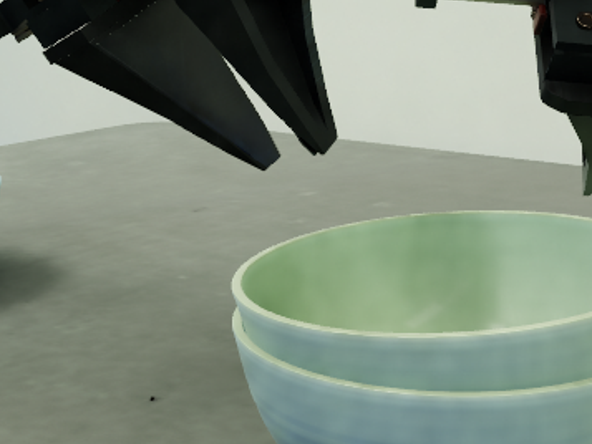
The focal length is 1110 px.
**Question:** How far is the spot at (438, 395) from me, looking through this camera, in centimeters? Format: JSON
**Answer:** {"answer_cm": 28}

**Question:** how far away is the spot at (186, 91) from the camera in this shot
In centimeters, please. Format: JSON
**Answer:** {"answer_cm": 37}

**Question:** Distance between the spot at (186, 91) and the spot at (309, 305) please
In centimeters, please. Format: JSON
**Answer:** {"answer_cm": 8}

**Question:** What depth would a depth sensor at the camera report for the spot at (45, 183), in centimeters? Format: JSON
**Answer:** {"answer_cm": 84}

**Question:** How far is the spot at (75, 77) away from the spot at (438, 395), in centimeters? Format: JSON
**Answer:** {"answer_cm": 101}

